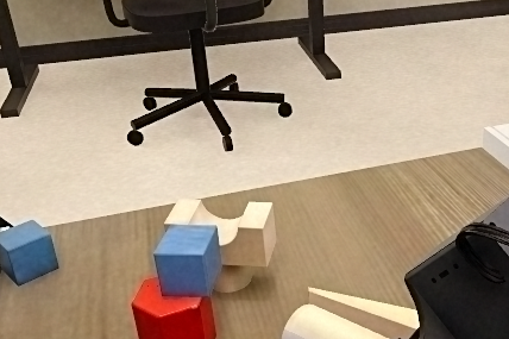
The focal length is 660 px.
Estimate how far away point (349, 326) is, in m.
0.303
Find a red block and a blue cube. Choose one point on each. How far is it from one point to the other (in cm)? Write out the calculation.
Red block: pixel (192, 324), depth ≈ 36.2 cm
Blue cube: pixel (16, 252), depth ≈ 44.2 cm
Difference across the image ≈ 13.5 cm
Depth difference = 44.2 - 36.2 = 8.0 cm
Straight-line distance = sqrt(difference across the image^2 + depth difference^2) = sqrt(13.5^2 + 8.0^2) = 15.7 cm
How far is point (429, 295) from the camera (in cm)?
23.7
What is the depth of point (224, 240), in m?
0.405
